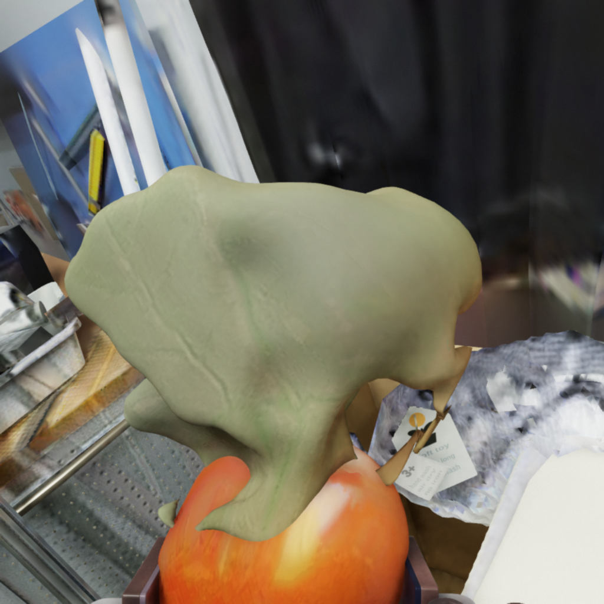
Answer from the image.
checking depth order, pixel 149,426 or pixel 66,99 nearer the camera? Pixel 149,426.
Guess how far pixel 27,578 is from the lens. 0.847 meters.
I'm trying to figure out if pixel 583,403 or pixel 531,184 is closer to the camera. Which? Pixel 583,403.
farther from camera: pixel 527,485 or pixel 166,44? Pixel 166,44.
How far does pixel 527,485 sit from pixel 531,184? 0.290 meters.
